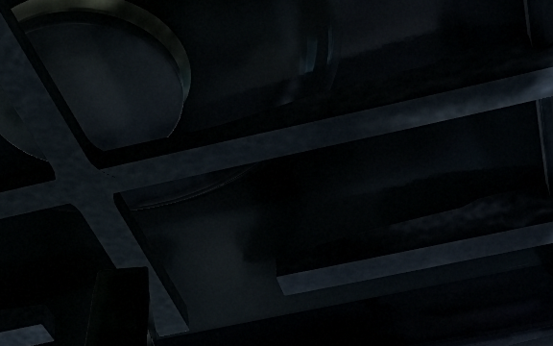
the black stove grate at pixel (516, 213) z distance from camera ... 0.33 meters
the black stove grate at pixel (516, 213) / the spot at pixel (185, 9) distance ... 0.11 meters
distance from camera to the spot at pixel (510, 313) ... 0.37 meters
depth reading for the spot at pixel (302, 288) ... 0.34 meters
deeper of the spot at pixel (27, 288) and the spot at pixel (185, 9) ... the spot at pixel (27, 288)
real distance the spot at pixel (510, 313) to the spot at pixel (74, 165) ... 0.15 meters
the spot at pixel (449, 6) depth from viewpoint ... 0.33 meters
